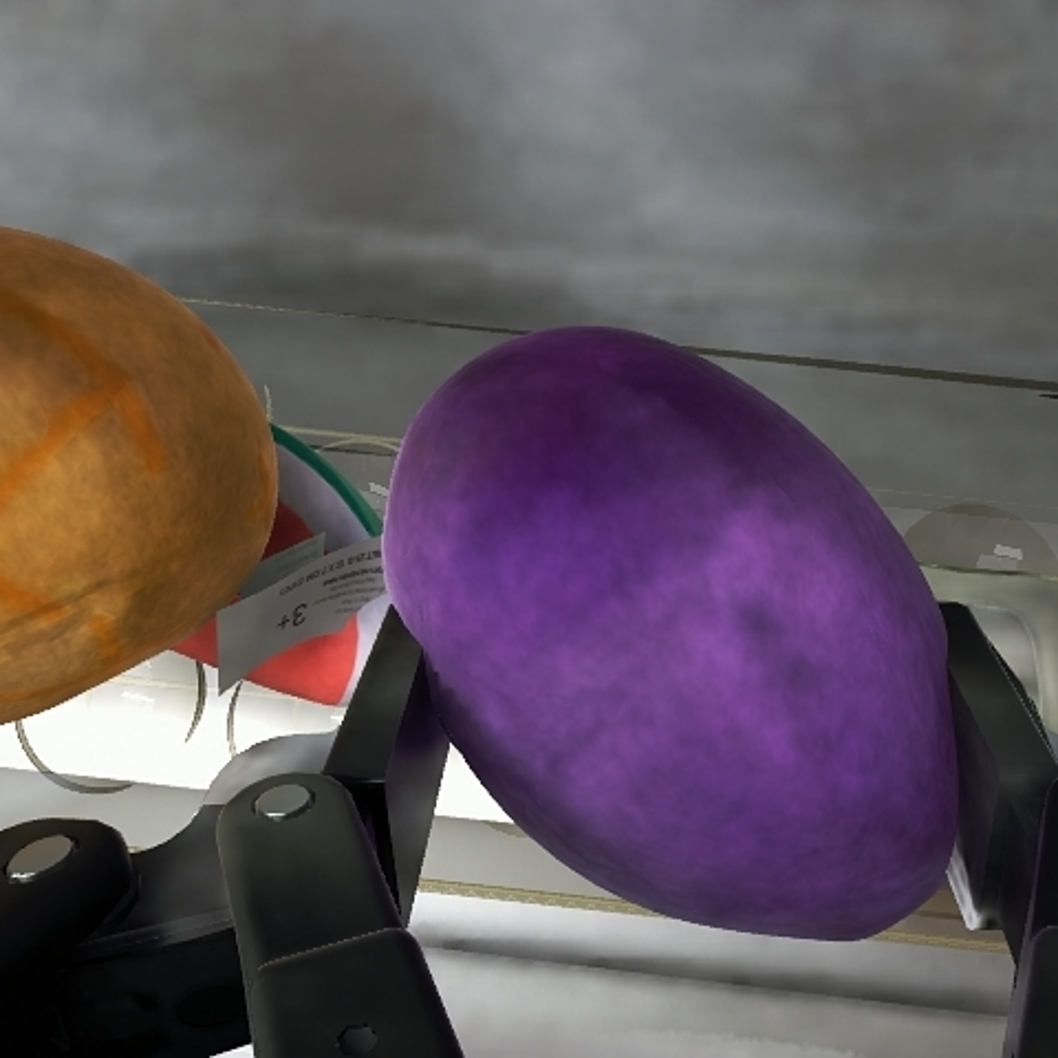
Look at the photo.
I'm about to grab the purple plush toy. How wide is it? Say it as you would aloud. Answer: Fifty-seven millimetres
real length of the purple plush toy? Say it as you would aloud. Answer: Eighty-one millimetres
